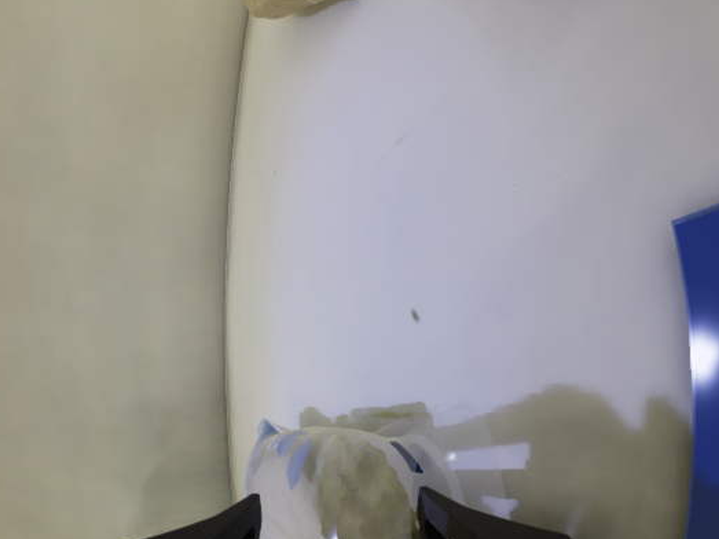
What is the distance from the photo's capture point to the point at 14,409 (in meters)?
0.44

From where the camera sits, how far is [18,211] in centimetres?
39.3

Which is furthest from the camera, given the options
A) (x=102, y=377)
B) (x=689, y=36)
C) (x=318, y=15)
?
(x=102, y=377)

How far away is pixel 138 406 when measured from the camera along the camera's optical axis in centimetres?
55.5

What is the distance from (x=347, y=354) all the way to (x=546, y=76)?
174 millimetres

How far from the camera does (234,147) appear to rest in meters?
0.52

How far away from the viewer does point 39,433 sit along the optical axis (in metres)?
0.47

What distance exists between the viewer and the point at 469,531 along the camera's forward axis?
0.08m

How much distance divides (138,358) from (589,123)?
0.64 m

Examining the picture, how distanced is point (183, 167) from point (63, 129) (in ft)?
0.63

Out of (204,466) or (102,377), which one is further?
(204,466)

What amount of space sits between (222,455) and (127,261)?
1.359ft

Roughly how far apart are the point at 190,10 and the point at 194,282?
41.8 cm

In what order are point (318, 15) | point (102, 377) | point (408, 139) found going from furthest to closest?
point (102, 377) > point (318, 15) > point (408, 139)

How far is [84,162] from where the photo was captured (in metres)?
0.43

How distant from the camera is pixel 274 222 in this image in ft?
1.12

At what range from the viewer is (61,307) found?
45.9 centimetres

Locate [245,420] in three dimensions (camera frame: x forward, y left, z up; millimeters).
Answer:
(496, 156, -213)

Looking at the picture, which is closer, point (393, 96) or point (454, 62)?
point (454, 62)

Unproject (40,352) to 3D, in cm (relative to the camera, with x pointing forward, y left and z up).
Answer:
(45.4, 50.0, -14.6)

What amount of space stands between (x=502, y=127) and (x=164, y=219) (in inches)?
20.29

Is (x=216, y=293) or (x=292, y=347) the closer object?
(x=292, y=347)

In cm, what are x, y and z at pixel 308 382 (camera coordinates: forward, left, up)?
(27.4, 3.7, -8.4)
